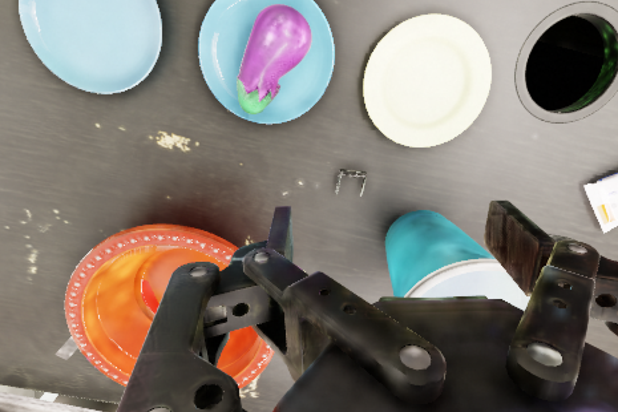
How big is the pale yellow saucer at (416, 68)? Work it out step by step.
True size ≈ 9.5 cm
Edges: (384, 37), (470, 123)
Apparent size = √((470 − 384)² + (123 − 37)²) = 122 px
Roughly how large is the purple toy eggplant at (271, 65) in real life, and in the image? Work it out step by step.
True size ≈ 7.6 cm
Edges: (255, 114), (291, 6)
Apparent size = √((291 − 255)² + (114 − 6)²) = 114 px
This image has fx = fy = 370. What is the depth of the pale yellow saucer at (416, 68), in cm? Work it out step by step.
Depth = focal length × true size ÷ apparent size = 370 × 9.5 ÷ 122 = 28.8 cm
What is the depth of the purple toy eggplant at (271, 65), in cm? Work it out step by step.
Depth = focal length × true size ÷ apparent size = 370 × 7.6 ÷ 114 = 24.7 cm
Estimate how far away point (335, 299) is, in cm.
8.9
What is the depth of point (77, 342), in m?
0.313
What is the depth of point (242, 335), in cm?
34.7
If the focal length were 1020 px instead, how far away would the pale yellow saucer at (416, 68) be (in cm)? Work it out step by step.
Depth = focal length × true size ÷ apparent size = 1020 × 9.5 ÷ 122 = 79.4 cm
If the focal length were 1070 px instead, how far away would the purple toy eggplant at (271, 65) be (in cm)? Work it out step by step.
Depth = focal length × true size ÷ apparent size = 1070 × 7.6 ÷ 114 = 71.3 cm
